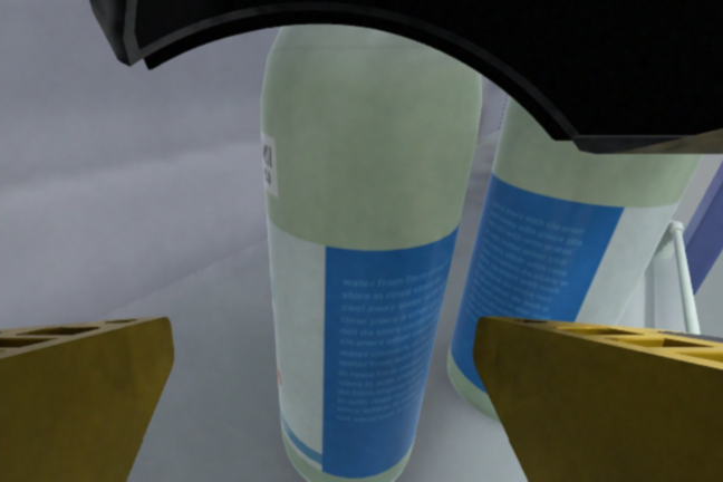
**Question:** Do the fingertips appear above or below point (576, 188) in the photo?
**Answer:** Below.

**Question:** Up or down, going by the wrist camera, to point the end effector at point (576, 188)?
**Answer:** up

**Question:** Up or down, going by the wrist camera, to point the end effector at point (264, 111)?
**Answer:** up

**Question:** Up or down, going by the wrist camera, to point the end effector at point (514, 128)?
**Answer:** up

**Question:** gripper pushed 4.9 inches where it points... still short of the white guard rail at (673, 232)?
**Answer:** Yes.

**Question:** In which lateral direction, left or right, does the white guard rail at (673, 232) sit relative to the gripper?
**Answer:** right

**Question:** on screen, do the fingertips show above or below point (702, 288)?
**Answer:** Below.

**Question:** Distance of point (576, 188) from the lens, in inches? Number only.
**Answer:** 4.4

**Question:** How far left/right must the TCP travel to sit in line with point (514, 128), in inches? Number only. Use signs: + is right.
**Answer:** +2.7

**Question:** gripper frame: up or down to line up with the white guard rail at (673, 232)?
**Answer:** down

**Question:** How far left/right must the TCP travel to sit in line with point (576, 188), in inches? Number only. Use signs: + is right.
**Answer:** +3.2

